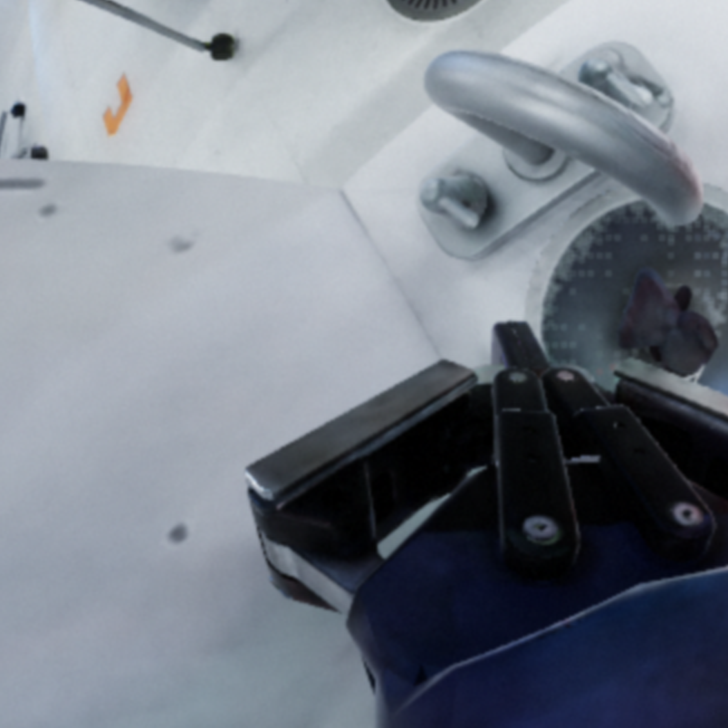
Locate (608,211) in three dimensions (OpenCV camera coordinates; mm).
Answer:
(126, -81, 245)

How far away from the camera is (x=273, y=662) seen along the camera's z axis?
149 mm

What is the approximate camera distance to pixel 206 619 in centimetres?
14.3

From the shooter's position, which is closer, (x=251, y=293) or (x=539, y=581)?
(x=539, y=581)

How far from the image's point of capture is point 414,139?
0.994 ft

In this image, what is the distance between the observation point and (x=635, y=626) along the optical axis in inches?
1.47

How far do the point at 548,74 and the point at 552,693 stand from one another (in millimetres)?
128

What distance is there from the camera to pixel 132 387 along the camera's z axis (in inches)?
6.55

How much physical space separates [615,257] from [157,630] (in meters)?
0.291

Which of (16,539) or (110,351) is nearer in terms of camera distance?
(16,539)

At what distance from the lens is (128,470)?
151 millimetres

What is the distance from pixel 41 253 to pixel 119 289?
0.033 metres

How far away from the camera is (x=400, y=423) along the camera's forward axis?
0.105 m

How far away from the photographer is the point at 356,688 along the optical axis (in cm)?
16.3

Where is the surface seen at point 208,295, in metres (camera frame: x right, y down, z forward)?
(-0.065, -0.028, 0.211)

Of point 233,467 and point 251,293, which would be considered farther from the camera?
point 251,293

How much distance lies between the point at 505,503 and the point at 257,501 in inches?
1.65
